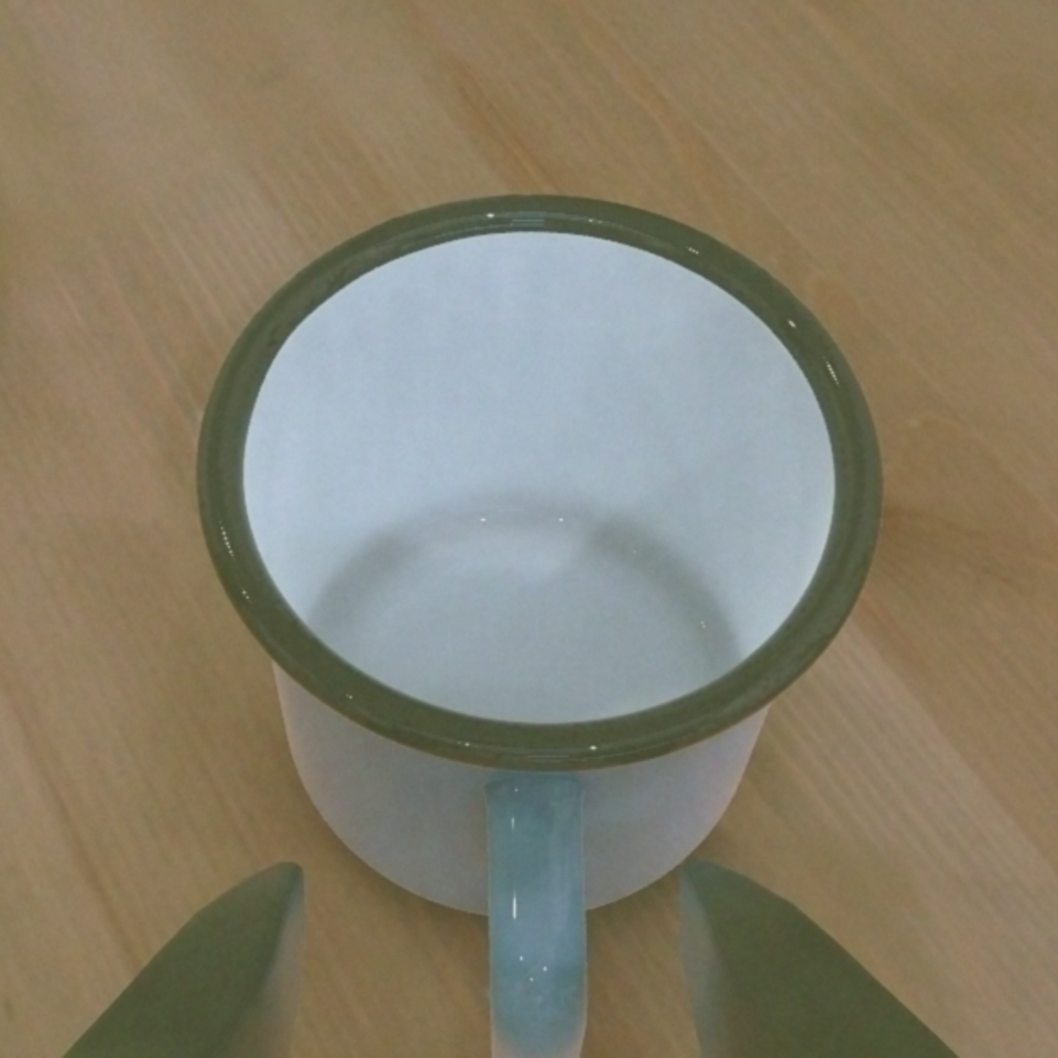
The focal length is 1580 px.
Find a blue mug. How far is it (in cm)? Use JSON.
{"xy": [519, 600], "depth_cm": 28.6}
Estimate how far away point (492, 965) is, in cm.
19.7
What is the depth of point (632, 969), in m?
0.252
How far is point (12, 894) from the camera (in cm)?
26.0
